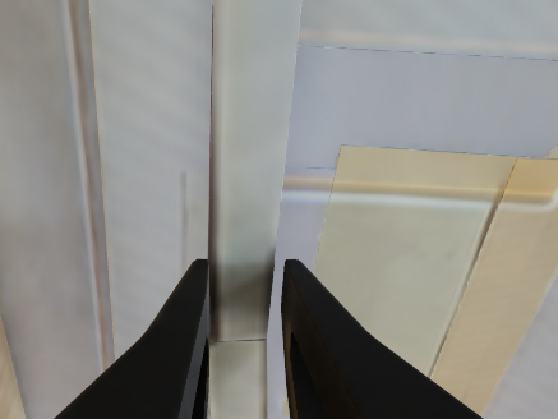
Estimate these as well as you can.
Input: In terms of distance from the camera, does the surface at (124,270) exceed the surface at (423,3)? Return a boolean.
Output: true
Input: Tell me how far into the scene the surface at (342,146) sits, measured from the camera.
Output: 0.148 metres from the camera.
Input: Tell me how far into the scene the surface at (180,340) sits, measured from the camera.
Output: Maybe 0.068 metres.
Input: depth of the surface at (557,404)
Output: Close to 0.227 metres.
Input: Not the pixel distance, the real one: how far is the surface at (342,146) from the surface at (423,3)?
Output: Best guess: 0.042 metres.
Input: Estimate depth: the surface at (206,166).
Output: Looks like 0.148 metres.
Input: How far is the surface at (484,141) from where the picture was taken?
Output: Roughly 0.153 metres.
